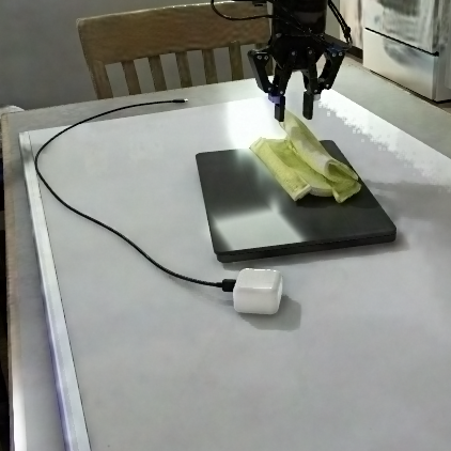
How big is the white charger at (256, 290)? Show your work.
Physical span ≈ 5.0 cm
Endpoints: (233, 289), (282, 292)
Span in the image = √((282 − 233)² + (292 − 289)²) = 49 px
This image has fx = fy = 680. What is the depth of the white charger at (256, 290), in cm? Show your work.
Distance from the camera = focal length × physical span / span in the image = 680 × 5.0 / 49 = 69.4 cm
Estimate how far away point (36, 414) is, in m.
0.575
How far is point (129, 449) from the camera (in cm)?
52.2
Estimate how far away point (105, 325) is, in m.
0.668
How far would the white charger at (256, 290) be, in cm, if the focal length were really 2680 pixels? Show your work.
Distance from the camera = focal length × physical span / span in the image = 2680 × 5.0 / 49 = 273.5 cm
